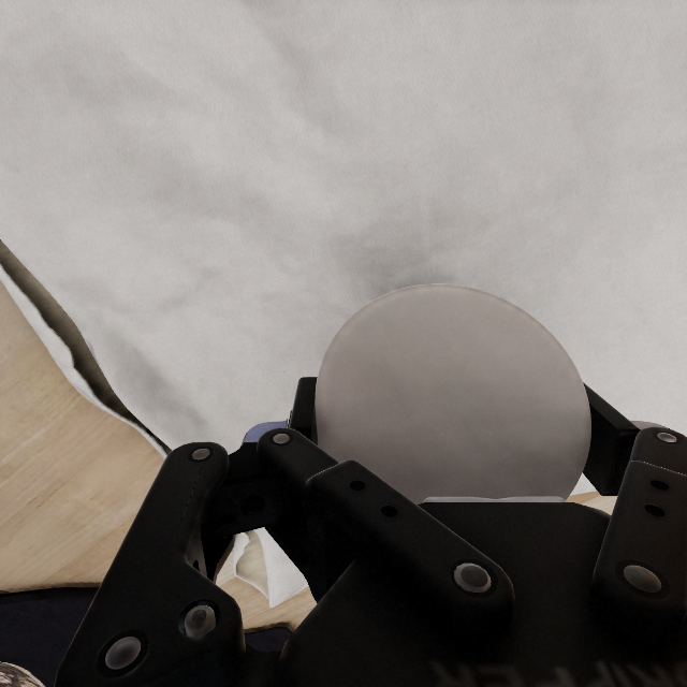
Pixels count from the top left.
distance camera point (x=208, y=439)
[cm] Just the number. 27.7
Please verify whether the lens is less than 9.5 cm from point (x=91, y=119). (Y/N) N
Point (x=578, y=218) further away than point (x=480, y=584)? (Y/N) Y
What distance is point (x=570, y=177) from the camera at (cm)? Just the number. 20.2
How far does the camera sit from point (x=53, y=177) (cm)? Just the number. 19.2
